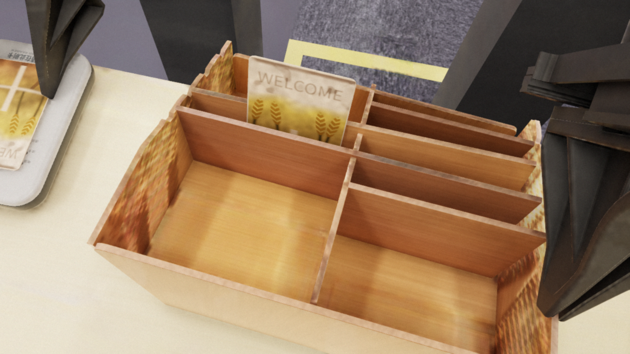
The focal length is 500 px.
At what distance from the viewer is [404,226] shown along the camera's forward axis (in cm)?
25.1

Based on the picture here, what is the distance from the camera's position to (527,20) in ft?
2.003

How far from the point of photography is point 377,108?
28.4cm

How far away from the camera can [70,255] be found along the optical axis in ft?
1.130

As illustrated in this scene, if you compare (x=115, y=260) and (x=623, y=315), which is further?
(x=623, y=315)

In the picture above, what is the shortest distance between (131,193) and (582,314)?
1.017 feet

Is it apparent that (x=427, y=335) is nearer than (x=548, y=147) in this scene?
No

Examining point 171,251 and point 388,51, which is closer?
point 171,251

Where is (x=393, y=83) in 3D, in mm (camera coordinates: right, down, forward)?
(208, -247, 1319)

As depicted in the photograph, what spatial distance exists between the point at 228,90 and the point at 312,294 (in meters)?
0.176

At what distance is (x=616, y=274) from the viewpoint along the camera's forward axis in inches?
7.00

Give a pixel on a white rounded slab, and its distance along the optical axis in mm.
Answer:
(42, 169), 341 mm

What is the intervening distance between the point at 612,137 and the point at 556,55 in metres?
0.049

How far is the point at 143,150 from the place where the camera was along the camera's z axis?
23.0 cm

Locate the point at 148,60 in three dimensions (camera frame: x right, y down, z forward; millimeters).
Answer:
(-436, -306, 1303)

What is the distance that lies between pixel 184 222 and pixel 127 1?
1.286m

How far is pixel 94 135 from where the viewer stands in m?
0.382

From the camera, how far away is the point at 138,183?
23.4cm
